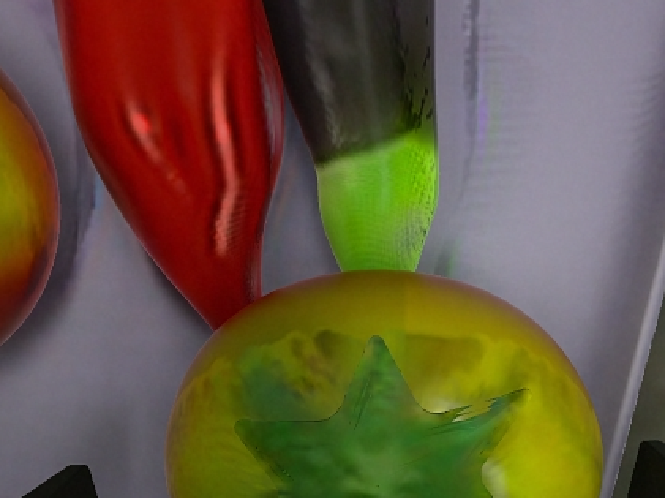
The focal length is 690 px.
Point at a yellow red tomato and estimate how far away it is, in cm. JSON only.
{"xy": [378, 433], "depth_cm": 9.6}
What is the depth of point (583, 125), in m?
0.150
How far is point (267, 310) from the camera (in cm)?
11.1
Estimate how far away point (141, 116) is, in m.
0.117
